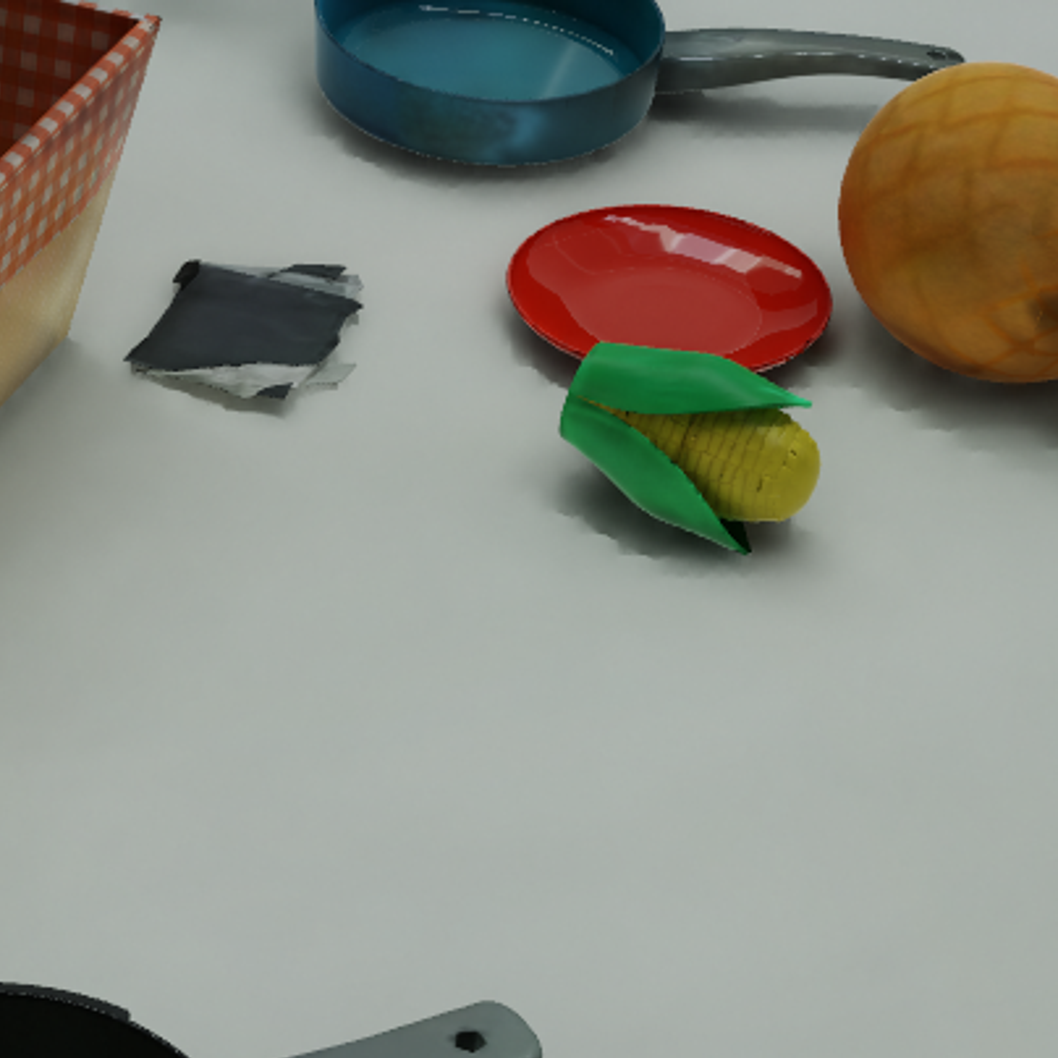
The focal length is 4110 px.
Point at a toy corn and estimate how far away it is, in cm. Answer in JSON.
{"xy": [635, 417], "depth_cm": 113.4}
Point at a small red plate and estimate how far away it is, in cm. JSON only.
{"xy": [587, 281], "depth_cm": 124.5}
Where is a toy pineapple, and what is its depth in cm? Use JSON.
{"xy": [933, 205], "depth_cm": 117.8}
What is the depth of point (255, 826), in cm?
103.9
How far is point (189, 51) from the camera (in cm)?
134.7
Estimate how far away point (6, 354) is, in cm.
115.6
